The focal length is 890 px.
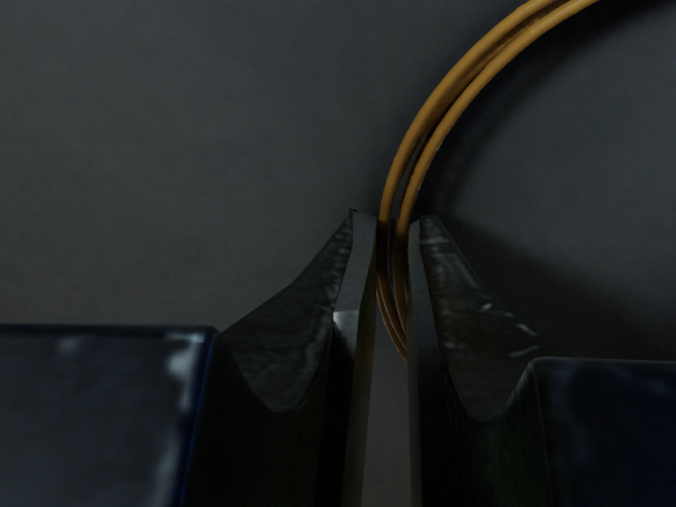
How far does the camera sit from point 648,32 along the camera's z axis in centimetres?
12.5

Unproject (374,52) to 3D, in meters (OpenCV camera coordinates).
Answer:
(0.005, -0.030, 0.133)

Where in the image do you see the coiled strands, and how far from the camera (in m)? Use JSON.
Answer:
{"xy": [506, 37], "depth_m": 0.120}

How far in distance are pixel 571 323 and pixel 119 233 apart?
0.289 ft

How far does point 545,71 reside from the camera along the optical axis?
0.131 metres

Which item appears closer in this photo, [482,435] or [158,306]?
[482,435]

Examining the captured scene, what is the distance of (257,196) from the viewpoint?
0.157m

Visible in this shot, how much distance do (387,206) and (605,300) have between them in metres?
0.049

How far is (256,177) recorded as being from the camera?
15.4cm

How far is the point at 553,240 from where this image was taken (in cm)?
15.4

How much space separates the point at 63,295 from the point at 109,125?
0.055 m

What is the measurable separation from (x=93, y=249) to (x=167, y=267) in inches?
0.60

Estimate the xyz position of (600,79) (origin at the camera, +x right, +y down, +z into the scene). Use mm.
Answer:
(39, -26, 131)

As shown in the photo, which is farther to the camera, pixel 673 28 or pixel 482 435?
pixel 673 28

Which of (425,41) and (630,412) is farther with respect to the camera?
(425,41)

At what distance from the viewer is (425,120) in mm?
129

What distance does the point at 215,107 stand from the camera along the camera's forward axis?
0.144 m

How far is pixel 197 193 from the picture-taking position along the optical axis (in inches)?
6.28
